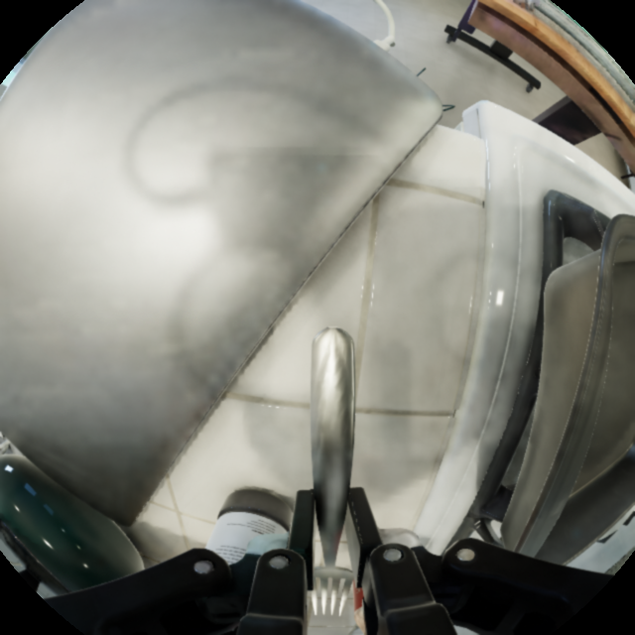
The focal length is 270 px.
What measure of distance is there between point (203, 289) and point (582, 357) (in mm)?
146

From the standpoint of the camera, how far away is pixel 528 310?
0.125 meters

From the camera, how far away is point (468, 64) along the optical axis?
0.838 metres

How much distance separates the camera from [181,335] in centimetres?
10.1

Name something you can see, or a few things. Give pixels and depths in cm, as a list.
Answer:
- fork (338, 444): 8.1 cm

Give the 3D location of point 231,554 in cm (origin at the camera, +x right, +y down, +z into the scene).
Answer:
(-3.9, 10.8, 8.6)

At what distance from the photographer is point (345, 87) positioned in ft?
0.272

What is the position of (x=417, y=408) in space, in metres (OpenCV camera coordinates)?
(0.051, 0.046, 0.127)

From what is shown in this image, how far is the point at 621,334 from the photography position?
0.093 metres

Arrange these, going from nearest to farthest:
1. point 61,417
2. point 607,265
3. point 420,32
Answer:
point 607,265
point 61,417
point 420,32

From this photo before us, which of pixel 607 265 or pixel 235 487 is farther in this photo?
pixel 235 487

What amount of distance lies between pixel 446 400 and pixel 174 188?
6.23 inches

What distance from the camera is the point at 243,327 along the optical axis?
10.6 cm

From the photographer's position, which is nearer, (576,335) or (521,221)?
(576,335)

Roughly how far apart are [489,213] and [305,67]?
114mm

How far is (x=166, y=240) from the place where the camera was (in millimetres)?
90

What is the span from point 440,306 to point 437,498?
131 millimetres

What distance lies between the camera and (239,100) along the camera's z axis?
7.9 centimetres
